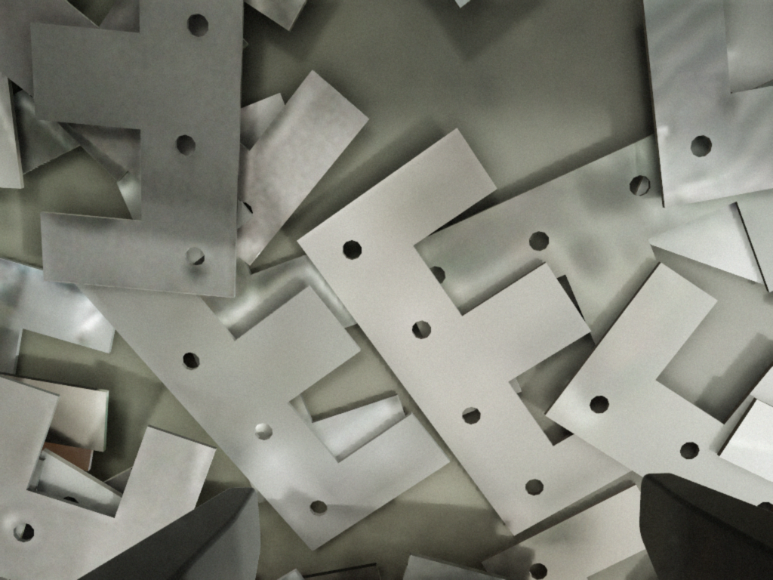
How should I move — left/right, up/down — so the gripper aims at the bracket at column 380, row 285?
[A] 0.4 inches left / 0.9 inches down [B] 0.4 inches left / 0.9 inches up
B
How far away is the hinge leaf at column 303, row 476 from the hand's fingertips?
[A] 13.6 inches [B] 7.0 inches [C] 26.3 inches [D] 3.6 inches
D
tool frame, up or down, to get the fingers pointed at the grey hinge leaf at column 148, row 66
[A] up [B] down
A
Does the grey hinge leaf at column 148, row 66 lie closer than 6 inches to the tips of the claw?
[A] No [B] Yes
B
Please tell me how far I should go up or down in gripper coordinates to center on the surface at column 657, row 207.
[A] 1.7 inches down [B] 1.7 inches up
B
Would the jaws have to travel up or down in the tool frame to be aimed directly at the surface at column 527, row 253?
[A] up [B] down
A
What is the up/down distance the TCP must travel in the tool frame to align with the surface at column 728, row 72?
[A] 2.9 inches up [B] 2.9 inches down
A
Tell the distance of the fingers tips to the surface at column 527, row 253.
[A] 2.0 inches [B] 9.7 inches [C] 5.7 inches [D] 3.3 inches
D
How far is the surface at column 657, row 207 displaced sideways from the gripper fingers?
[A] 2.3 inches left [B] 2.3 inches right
B
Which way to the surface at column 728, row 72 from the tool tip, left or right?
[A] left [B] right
B
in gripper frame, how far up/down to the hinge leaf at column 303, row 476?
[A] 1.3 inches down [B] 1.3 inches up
A
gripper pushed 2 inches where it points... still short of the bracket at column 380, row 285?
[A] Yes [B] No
A
